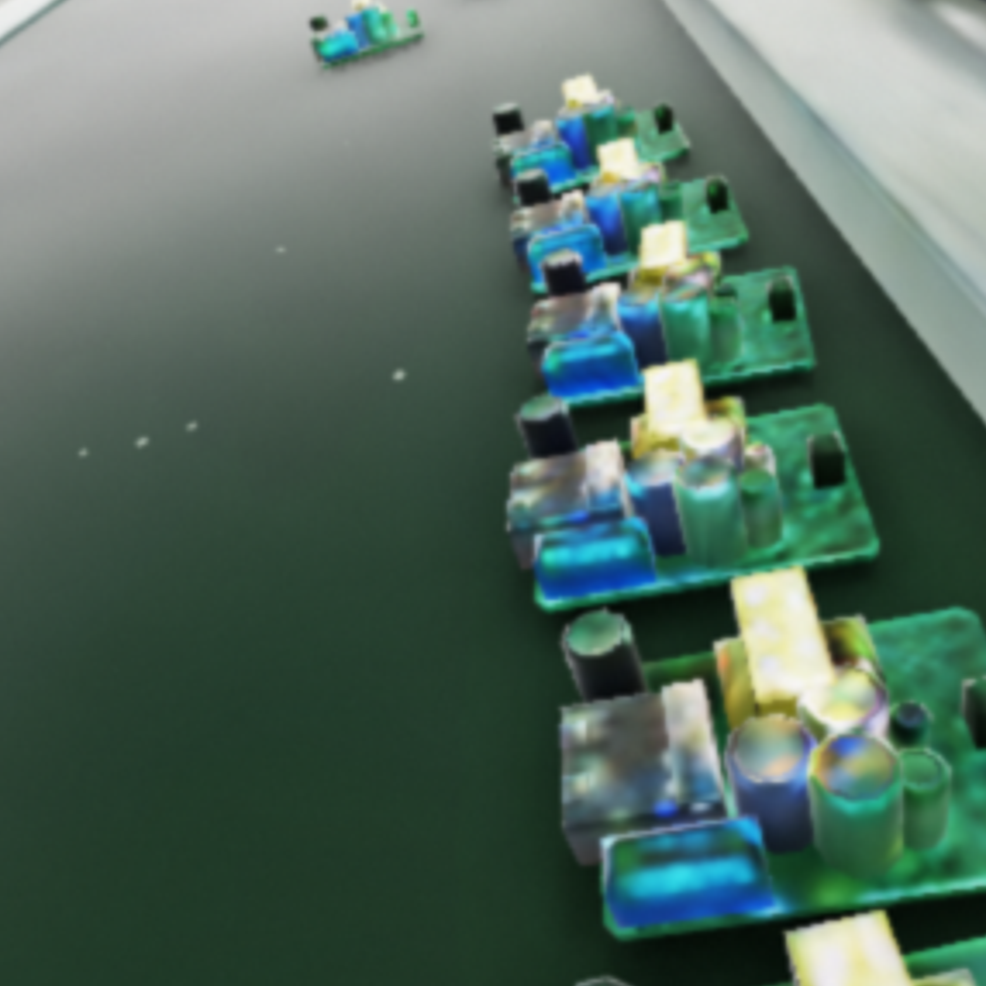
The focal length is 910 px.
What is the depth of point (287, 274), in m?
0.22
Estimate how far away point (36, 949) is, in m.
0.10
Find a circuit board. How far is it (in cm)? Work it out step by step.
Location: (732, 763)
Edges: (791, 568), (837, 912)
Size in the image = sqrt((837 - 791)^2 + (912 - 568)^2) = 347 px
True size: about 3.1 cm
Distance from the camera = focal length * true size / size in the image = 910 * 3.1 / 347 = 8.1 cm
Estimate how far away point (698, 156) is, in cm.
21.0
